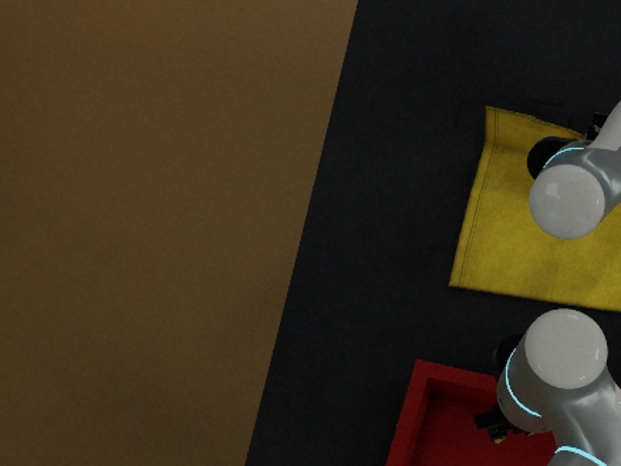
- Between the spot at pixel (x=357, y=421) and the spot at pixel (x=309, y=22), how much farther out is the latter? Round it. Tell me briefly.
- Something like 1.1m.
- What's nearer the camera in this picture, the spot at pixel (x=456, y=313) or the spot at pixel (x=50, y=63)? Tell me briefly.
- The spot at pixel (x=456, y=313) is the nearer one.
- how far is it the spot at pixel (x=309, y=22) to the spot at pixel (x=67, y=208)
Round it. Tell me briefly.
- They're about 0.5m apart.
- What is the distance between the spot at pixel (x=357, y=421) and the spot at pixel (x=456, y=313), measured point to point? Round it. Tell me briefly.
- Straight line: 0.2m.
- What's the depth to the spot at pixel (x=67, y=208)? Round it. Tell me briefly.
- Somewhere near 4.9m.
